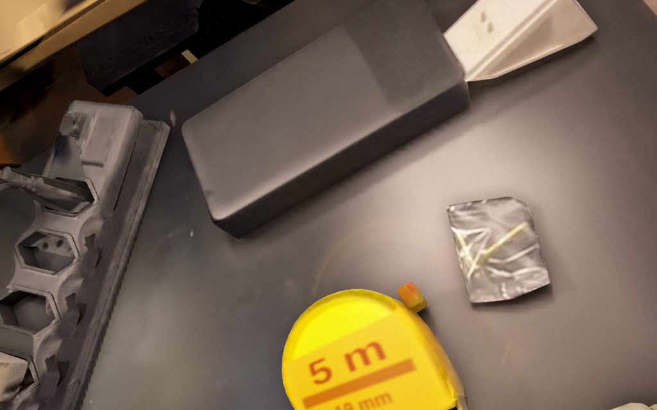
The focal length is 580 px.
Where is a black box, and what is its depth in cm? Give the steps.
Pixel: (306, 105)
Opposite edges: (198, 183), (446, 41)
Size in pixels = sqrt((446 - 198)^2 + (183 - 41)^2) = 286 px
True size: about 14.7 cm
Distance = focal length * true size / size in pixels = 580 * 14.7 / 286 = 29.8 cm
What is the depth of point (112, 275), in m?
0.338
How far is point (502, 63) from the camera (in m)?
0.277
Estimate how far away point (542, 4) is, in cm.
26.5
